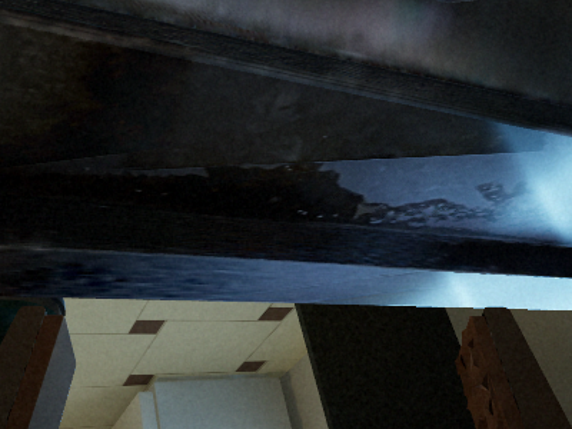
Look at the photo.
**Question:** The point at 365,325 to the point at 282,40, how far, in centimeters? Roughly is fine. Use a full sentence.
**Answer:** The straight-line distance between the point at 365,325 and the point at 282,40 is 179 cm.

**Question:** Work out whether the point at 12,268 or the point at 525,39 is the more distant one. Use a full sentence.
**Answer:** Comparing the point at 12,268 with the point at 525,39, the object at greater depth is the point at 525,39.

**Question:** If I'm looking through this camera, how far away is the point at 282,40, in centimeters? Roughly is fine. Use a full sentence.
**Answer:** The distance between the lens and the point at 282,40 is 25 cm.

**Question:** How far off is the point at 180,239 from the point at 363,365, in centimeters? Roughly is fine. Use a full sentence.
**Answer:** The real-world distance between the point at 363,365 and the point at 180,239 is approximately 168 cm.

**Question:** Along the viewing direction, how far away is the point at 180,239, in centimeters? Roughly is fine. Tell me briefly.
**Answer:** The point at 180,239 is at a depth of 28 cm.

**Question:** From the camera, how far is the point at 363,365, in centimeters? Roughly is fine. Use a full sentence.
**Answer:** In this image, the depth of the point at 363,365 is roughly 189 cm.

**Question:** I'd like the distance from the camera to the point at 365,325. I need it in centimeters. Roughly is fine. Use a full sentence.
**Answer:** In camera coordinates, the point at 365,325 has a depth of 198 cm.

